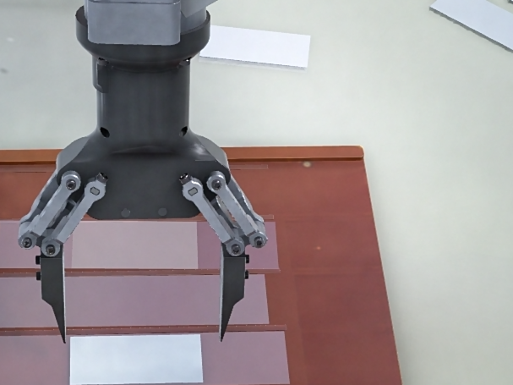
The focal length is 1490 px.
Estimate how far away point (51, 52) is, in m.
1.058
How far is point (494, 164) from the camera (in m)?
1.009
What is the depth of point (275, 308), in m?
0.900
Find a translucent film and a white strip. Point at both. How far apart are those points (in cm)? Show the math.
Translucent film: pixel (8, 361), depth ≈ 86.1 cm
White strip: pixel (84, 367), depth ≈ 85.9 cm
Difference across the image ≈ 4.4 cm
Depth difference = 86.1 - 85.9 = 0.2 cm
Straight-line distance = √(difference across the image² + depth difference²) = √(4.4² + 0.2²) = 4.4 cm
